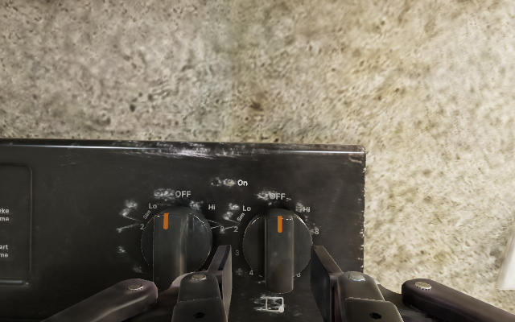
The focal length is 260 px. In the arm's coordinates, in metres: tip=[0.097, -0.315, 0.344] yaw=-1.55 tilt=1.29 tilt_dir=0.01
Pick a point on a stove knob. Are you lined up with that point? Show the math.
Stove knob: pixel (181, 246)
Where the gripper would land, going straight down: below the picture
Gap right in the picture ≈ -0.056 m
Gap up in the picture ≈ 0.035 m
Picture right, in the arm's axes = (cos(yaw), sin(yaw)) = (cos(-1.55), sin(-1.55)) = (0.021, -1.000)
Picture up, in the arm's axes = (-sin(yaw), cos(yaw)) = (1.000, 0.021)
Move = gap right · picture right + gap up · picture up = -0.056 · (0.021, -1.000) + 0.035 · (1.000, 0.021) = (0.034, 0.057) m
New position = tip + move = (0.097, -0.315) + (0.034, 0.057) = (0.131, -0.258) m
Distance to move = √(0.034² + 0.057²) = 0.066 m
Lined up (within 0.02 m)? 0.066 ≥ 0.02, so no
